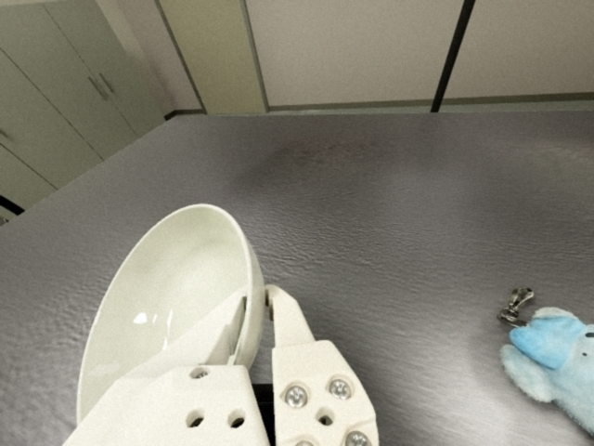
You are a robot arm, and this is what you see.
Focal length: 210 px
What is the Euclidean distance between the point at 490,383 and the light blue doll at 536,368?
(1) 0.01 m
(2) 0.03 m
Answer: (2) 0.03 m
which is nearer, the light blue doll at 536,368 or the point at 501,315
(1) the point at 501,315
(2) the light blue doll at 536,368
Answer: (2) the light blue doll at 536,368
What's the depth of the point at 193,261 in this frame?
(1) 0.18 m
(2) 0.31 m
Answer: (1) 0.18 m
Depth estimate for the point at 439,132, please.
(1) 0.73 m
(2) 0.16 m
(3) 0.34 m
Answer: (3) 0.34 m
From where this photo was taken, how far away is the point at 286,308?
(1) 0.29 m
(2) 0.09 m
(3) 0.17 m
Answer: (2) 0.09 m
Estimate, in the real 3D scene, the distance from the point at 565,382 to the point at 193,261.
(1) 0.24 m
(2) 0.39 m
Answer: (1) 0.24 m
